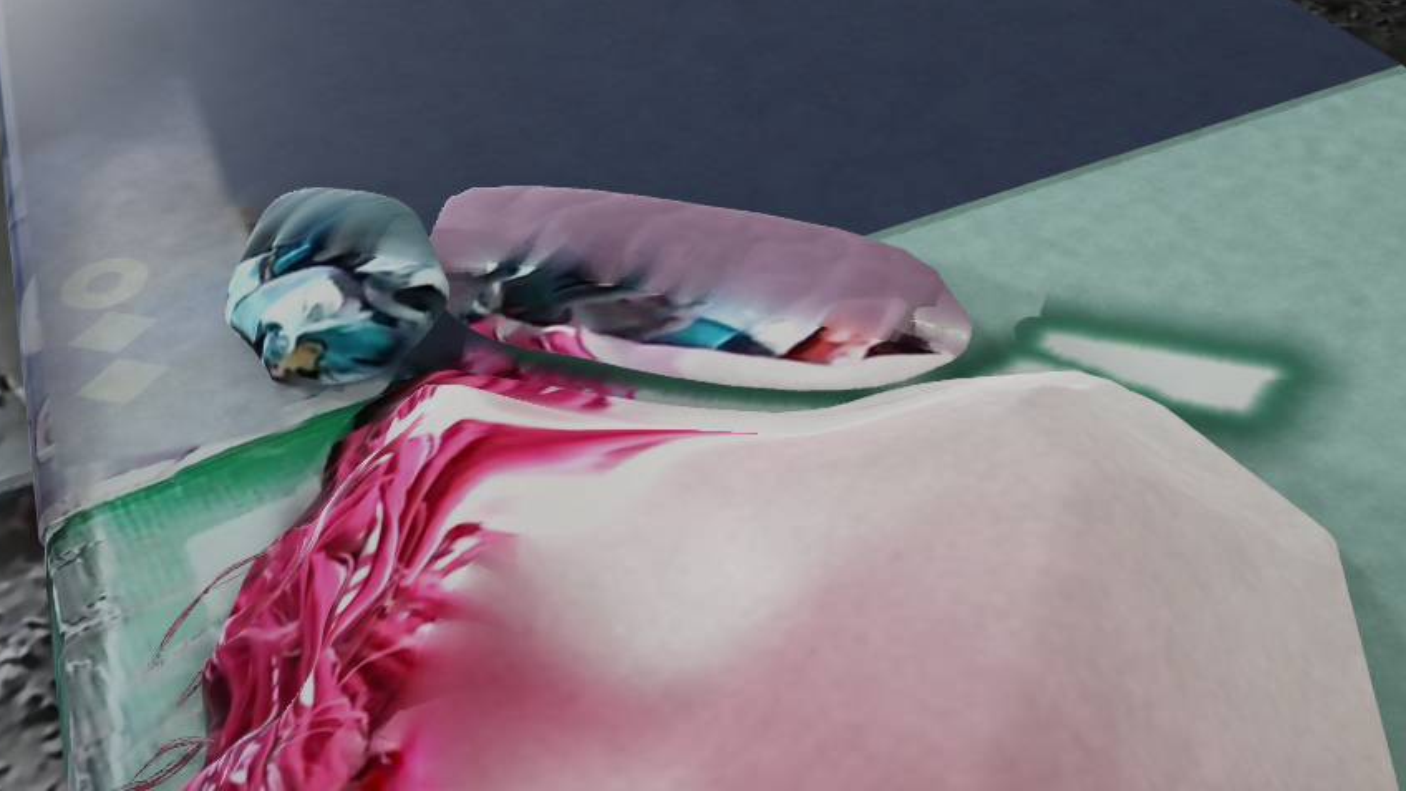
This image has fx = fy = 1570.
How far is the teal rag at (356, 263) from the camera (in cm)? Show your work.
Physical size ≈ 6.9 cm
Opposite edges: (252, 348), (417, 215)
Apparent size = sqrt((417 - 252)^2 + (348 - 215)^2) = 212 px
Distance from the camera = focal length * physical size / apparent size = 1570 * 6.9 / 212 = 51.1 cm
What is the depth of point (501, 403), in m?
0.406
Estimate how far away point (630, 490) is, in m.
0.384
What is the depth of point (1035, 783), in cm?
31.0
